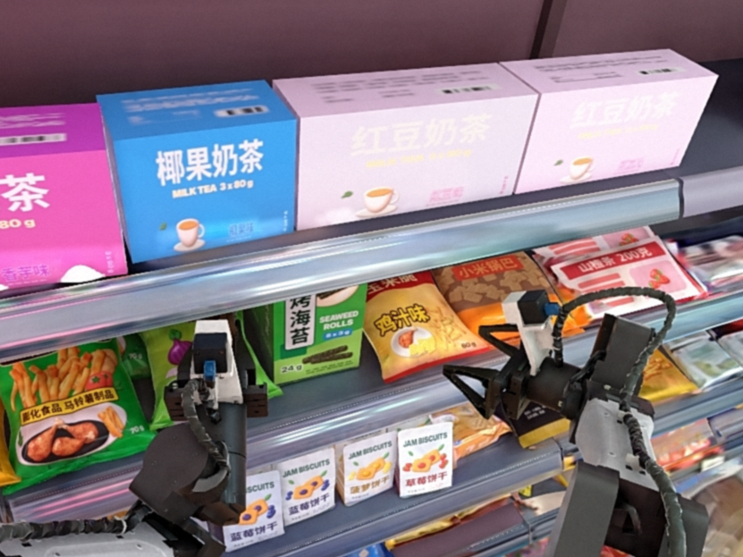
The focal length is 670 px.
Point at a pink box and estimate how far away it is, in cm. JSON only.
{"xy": [580, 94], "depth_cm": 79.4}
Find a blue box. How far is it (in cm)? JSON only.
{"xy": [163, 144], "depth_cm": 60.7}
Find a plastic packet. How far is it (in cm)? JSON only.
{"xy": [742, 251], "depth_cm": 126.9}
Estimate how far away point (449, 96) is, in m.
0.734
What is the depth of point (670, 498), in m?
0.440
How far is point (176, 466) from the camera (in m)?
0.556
